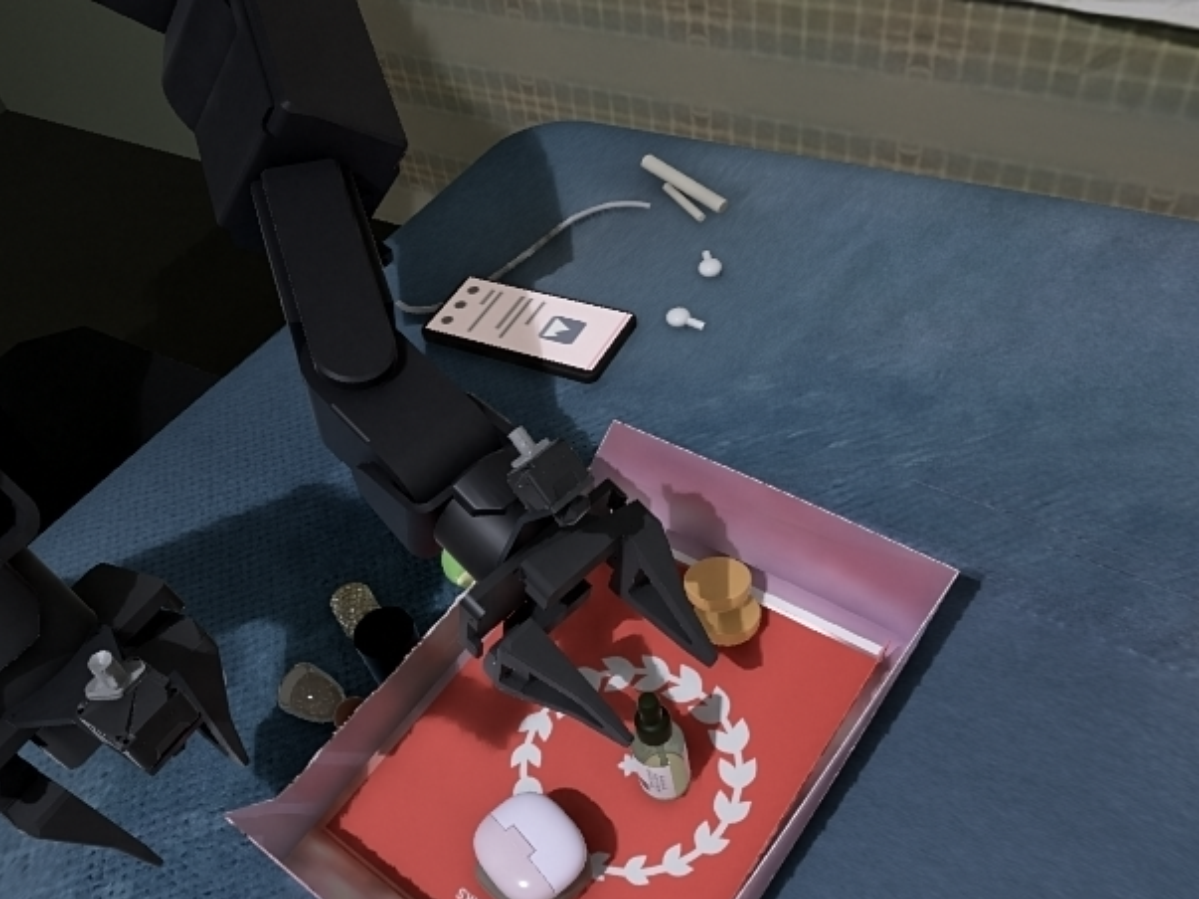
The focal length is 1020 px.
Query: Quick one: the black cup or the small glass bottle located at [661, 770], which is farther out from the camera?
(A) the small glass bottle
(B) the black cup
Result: (B) the black cup
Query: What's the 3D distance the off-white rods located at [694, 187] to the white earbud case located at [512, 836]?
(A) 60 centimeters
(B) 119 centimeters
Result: (A) 60 centimeters
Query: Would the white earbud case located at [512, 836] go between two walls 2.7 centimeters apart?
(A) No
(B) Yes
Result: (A) No
